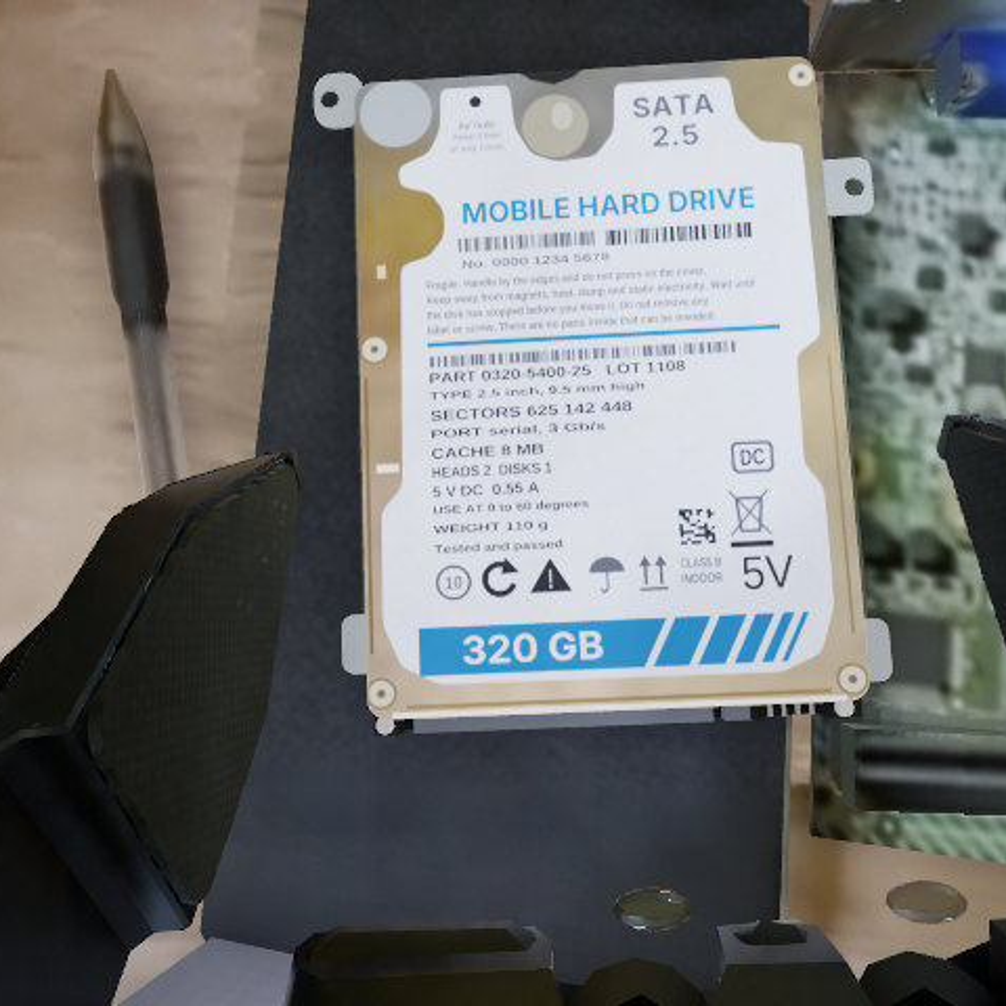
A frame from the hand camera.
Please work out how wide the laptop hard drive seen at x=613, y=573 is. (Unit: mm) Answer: 71mm
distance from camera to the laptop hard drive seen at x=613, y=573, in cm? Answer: 12.1cm
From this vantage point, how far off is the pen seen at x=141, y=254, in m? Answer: 0.160m
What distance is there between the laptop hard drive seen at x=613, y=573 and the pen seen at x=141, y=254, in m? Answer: 0.109m
